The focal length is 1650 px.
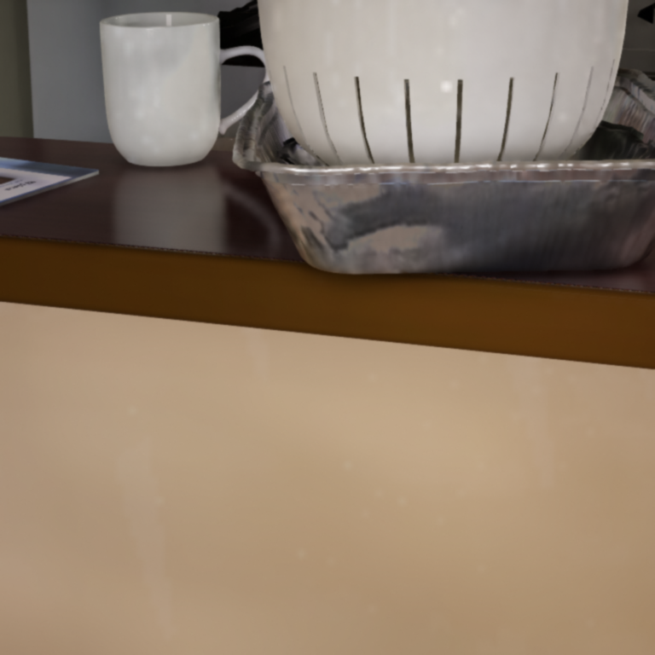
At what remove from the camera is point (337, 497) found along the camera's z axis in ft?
3.372

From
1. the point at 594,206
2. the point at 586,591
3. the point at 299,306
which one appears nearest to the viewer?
the point at 594,206

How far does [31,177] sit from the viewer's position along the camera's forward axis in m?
1.113

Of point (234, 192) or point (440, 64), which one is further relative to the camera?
point (234, 192)

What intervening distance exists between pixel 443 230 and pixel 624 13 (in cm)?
18.8

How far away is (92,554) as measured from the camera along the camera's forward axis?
1109 millimetres

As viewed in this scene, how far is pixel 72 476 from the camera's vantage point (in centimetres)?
109.5

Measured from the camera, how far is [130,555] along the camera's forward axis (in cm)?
109.8

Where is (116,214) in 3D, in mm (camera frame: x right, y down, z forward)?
(-131, -70, 1028)

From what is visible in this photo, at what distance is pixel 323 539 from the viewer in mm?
1041

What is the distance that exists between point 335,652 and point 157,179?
1.105 ft

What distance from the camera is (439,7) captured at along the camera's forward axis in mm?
876

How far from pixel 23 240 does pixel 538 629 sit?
389mm

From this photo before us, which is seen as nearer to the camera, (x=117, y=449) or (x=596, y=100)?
(x=596, y=100)

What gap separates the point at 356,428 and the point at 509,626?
6.06 inches

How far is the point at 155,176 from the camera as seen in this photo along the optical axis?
3.691 ft

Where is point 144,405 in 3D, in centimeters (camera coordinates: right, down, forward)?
(-11.7, 5.0, 105.8)
